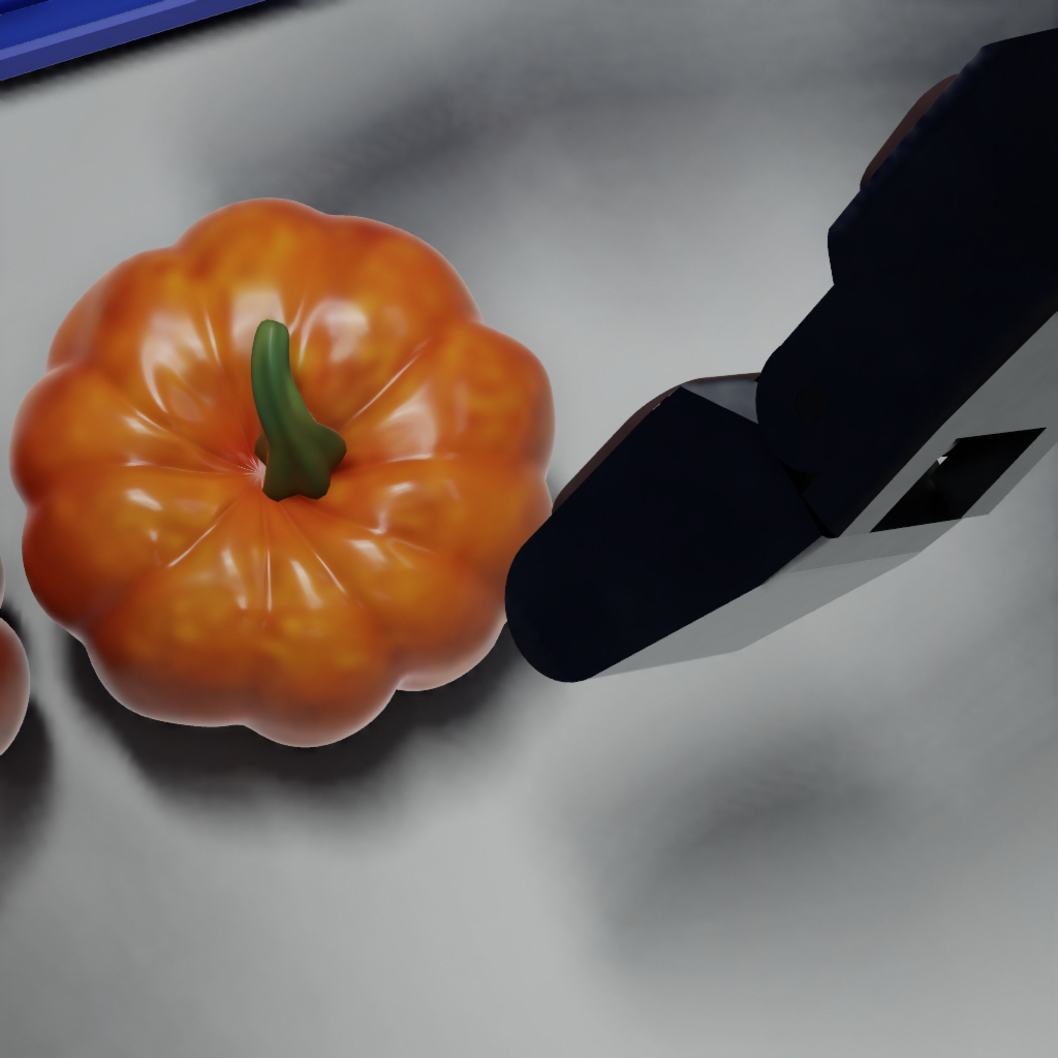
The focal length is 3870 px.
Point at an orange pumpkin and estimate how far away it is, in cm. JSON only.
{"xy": [201, 526], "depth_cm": 56.6}
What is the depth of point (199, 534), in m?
0.566
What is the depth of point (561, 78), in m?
0.652
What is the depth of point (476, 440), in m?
0.570
